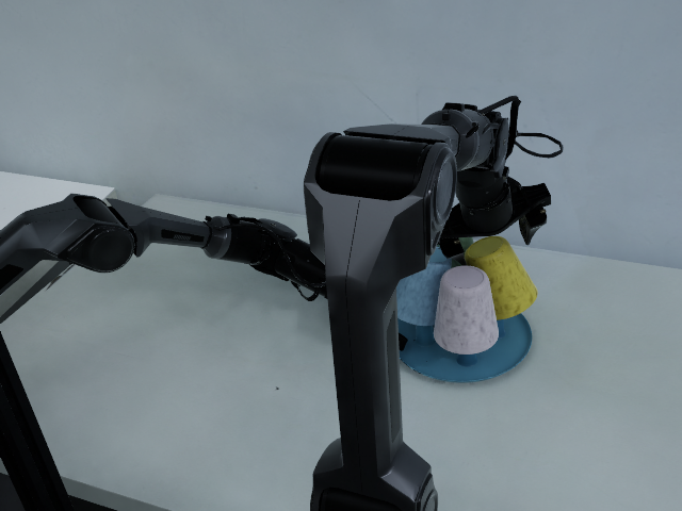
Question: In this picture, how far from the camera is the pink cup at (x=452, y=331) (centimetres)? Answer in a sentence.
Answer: In camera coordinates, the pink cup at (x=452, y=331) has a depth of 96cm.

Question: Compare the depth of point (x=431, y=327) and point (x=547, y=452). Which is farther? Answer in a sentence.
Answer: Between point (x=431, y=327) and point (x=547, y=452), the greater distance from the camera belongs to point (x=431, y=327).

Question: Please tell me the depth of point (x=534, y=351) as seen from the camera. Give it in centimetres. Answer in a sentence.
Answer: From the viewpoint of this photo, point (x=534, y=351) is 104cm away.

